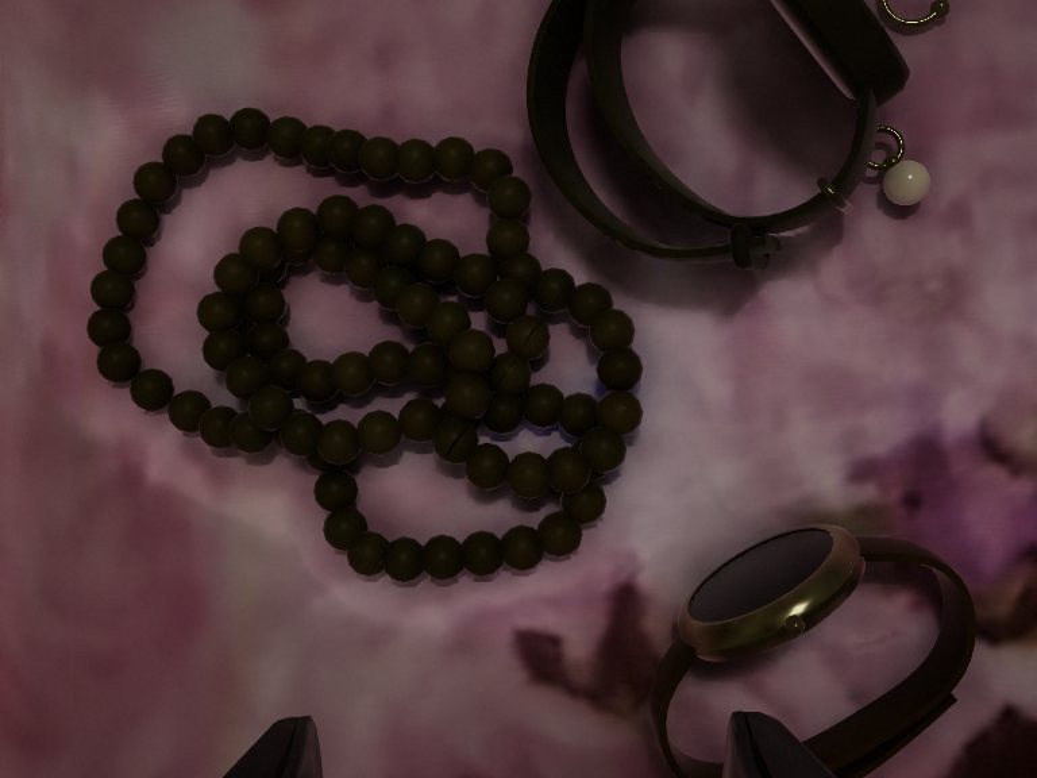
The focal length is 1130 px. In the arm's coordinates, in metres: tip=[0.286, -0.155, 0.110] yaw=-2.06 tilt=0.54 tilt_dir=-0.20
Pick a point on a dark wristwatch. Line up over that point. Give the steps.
Dark wristwatch: at (854, 68)
Where the gripper would land: (616, 604)
Error right in the image ≈ 0.044 m
Error up in the image ≈ 0.090 m
Image right, in the arm's axes = (cos(yaw), sin(yaw)) = (cos(-2.06), sin(-2.06)) = (-0.470, -0.883)
Image up, in the arm's axes = (-sin(yaw), cos(yaw)) = (0.883, -0.470)
Move = error right × image right + error up × image up = 0.044 × (-0.470, -0.883) + 0.090 × (0.883, -0.470) = (0.059, -0.081) m
New position = tip + move = (0.286, -0.155) + (0.059, -0.081) = (0.345, -0.236) m
Distance to move = √(0.059² + (-0.081)²) = 0.100 m
Already lined up (within 0.02 m)? 0.100 ≥ 0.02, so no
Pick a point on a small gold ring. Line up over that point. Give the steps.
Small gold ring: at (936, 11)
Where the gripper would land: (616, 604)
Error right in the image ≈ 0.063 m
Error up in the image ≈ 0.109 m
Image right, in the arm's axes = (cos(yaw), sin(yaw)) = (cos(-2.06), sin(-2.06)) = (-0.470, -0.883)
Image up, in the arm's axes = (-sin(yaw), cos(yaw)) = (0.883, -0.470)
Move = error right × image right + error up × image up = 0.063 × (-0.470, -0.883) + 0.109 × (0.883, -0.470) = (0.067, -0.107) m
New position = tip + move = (0.286, -0.155) + (0.067, -0.107) = (0.353, -0.262) m
Distance to move = √(0.067² + (-0.107)²) = 0.126 m
Already lined up (within 0.02 m)? 0.126 ≥ 0.02, so no
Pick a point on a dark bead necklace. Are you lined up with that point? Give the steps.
Dark bead necklace: at (615, 373)
Where the gripper would land: (616, 604)
Error right in the image ≈ 0.002 m
Error up in the image ≈ 0.043 m
Image right, in the arm's axes = (cos(yaw), sin(yaw)) = (cos(-2.06), sin(-2.06)) = (-0.470, -0.883)
Image up, in the arm's axes = (-sin(yaw), cos(yaw)) = (0.883, -0.470)
Move = error right × image right + error up × image up = 0.002 × (-0.470, -0.883) + 0.043 × (0.883, -0.470) = (0.037, -0.022) m
New position = tip + move = (0.286, -0.155) + (0.037, -0.022) = (0.323, -0.177) m
Distance to move = √(0.037² + (-0.022)²) = 0.043 m
Lined up (within 0.02 m)? 0.043 ≥ 0.02, so no
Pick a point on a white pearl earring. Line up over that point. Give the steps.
White pearl earring: at (899, 184)
Where the gripper would land: (616, 604)
Error right in the image ≈ 0.054 m
Error up in the image ≈ 0.077 m
Image right, in the arm's axes = (cos(yaw), sin(yaw)) = (cos(-2.06), sin(-2.06)) = (-0.470, -0.883)
Image up, in the arm's axes = (-sin(yaw), cos(yaw)) = (0.883, -0.470)
Move = error right × image right + error up × image up = 0.054 × (-0.470, -0.883) + 0.077 × (0.883, -0.470) = (0.043, -0.084) m
New position = tip + move = (0.286, -0.155) + (0.043, -0.084) = (0.329, -0.239) m
Distance to move = √(0.043² + (-0.084)²) = 0.094 m
Already lined up (within 0.02 m)? 0.094 ≥ 0.02, so no
